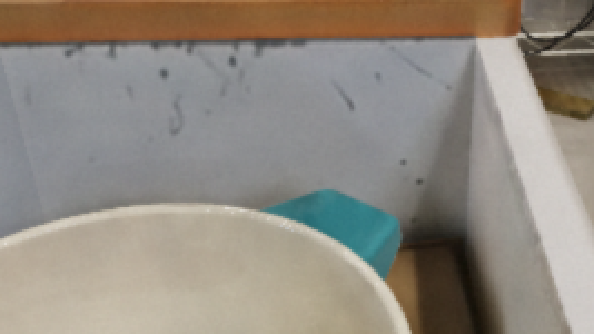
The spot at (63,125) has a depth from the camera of 29.5 cm.
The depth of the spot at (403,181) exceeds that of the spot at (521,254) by 9.2 cm.
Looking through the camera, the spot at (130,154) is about 29.9 cm away.
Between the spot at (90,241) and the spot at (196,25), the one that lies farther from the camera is the spot at (196,25).
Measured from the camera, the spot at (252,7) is 27.5 cm away.
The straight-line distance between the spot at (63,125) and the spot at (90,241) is 6.4 cm.
